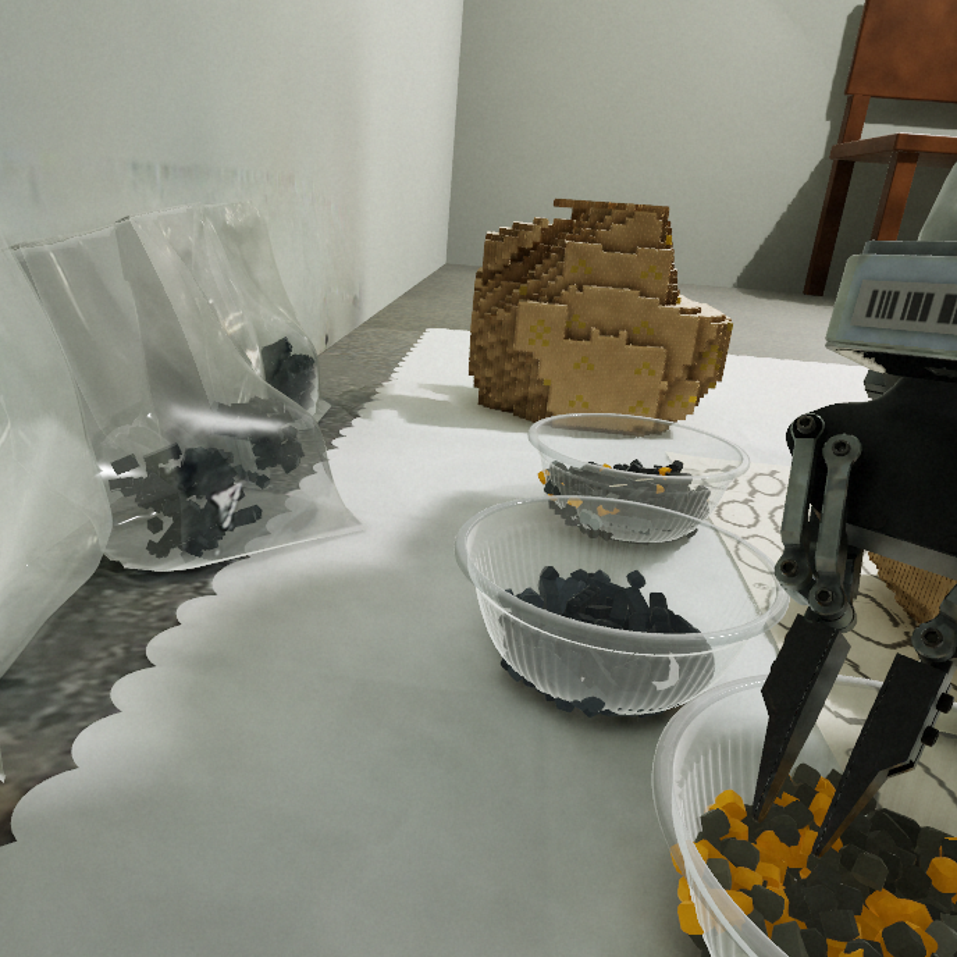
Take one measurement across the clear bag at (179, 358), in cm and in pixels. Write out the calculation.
True span ≈ 20.5 cm
Edges: (136, 217), (241, 556)
Span in the image = sqrt((241 - 136)^2 + (556 - 217)^2) = 355 px
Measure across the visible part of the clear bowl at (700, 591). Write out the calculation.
True span ≈ 11.8 cm
Edges: (457, 565), (750, 638)
Span in the image = sqrt((750 - 457)^2 + (638 - 565)^2) = 302 px
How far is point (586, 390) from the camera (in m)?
0.734
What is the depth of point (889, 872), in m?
0.233
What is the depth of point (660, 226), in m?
0.694
